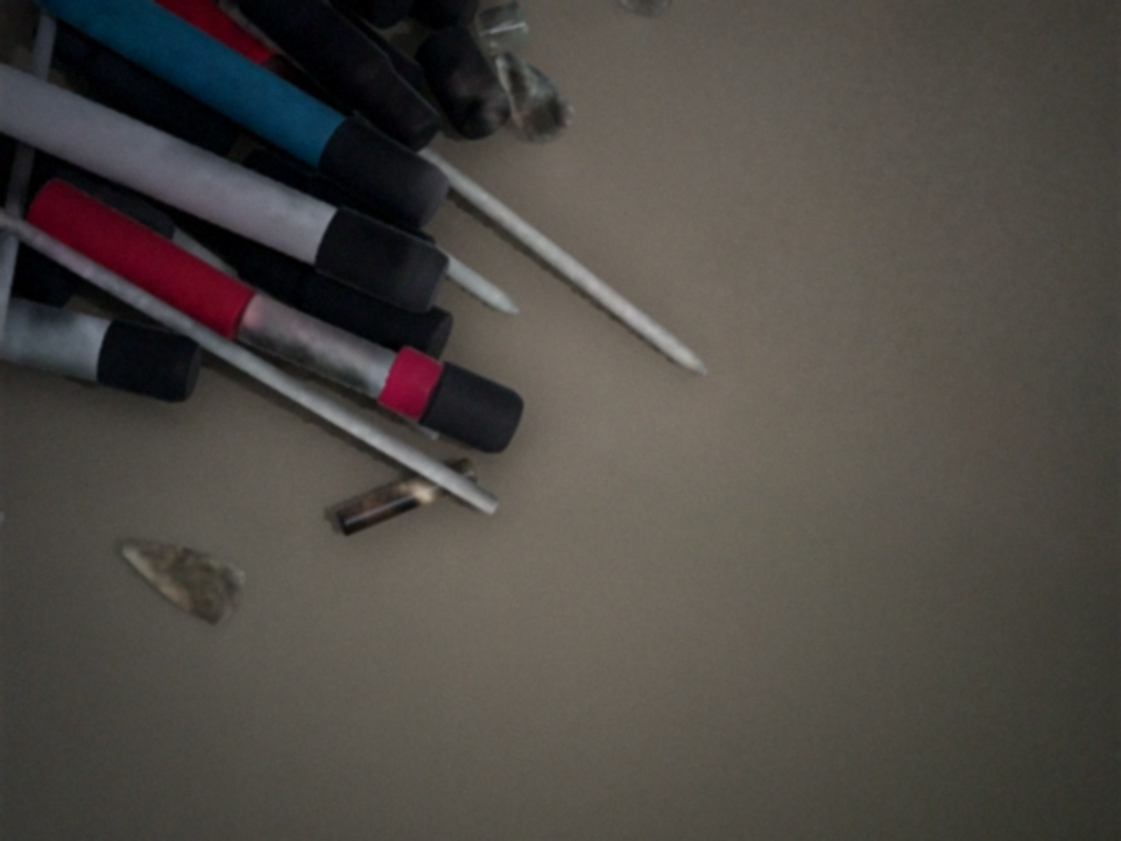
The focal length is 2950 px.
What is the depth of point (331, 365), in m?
0.452
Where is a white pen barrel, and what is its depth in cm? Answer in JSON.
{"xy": [107, 149], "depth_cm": 45.6}
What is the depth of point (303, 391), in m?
0.452
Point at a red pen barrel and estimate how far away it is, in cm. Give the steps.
Location: (191, 279)
Edge pixels: (29, 206), (515, 430)
Size in the image = sqrt((515 - 29)^2 + (430 - 206)^2) = 535 px
Actual size: about 8.3 cm
Depth = focal length * actual size / size in the image = 2950 * 8.3 / 535 = 45.8 cm
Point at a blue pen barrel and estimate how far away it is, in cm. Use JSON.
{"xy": [356, 165], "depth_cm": 46.3}
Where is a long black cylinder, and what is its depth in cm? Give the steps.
Location: (314, 51)
Edge pixels: (320, 86), (366, 37)
Size in the image = sqrt((366 - 320)^2 + (86 - 37)^2) = 67 px
Actual size: about 1.1 cm
Depth = focal length * actual size / size in the image = 2950 * 1.1 / 67 = 48.4 cm
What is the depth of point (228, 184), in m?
0.455
